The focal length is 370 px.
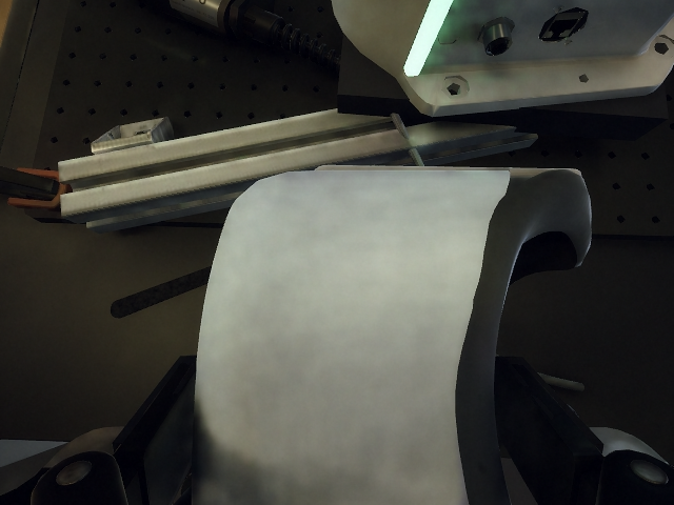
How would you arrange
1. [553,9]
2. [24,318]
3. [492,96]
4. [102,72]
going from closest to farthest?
[553,9] → [492,96] → [24,318] → [102,72]

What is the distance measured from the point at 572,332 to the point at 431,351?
0.237 meters

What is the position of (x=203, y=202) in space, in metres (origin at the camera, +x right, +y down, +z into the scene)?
(-0.094, -0.035, 0.264)

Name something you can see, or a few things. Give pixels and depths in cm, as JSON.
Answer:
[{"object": "white curved shell", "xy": [390, 282], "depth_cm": 9.3}]

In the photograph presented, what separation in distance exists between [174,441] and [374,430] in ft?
0.144

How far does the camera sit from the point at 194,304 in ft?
0.906

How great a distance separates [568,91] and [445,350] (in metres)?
0.212

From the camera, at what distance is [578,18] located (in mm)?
197

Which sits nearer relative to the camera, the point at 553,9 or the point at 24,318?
the point at 553,9

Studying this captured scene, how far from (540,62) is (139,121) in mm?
287

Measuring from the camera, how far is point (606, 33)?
20.8 cm

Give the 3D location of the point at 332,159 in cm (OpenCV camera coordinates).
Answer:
(-0.3, -6.1, 24.5)

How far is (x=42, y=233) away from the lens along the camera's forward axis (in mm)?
288

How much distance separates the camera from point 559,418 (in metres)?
0.079

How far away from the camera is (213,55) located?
30.7cm

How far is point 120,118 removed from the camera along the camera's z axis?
29.5 cm

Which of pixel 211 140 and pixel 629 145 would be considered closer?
pixel 211 140

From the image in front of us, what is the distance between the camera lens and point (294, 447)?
0.261 feet
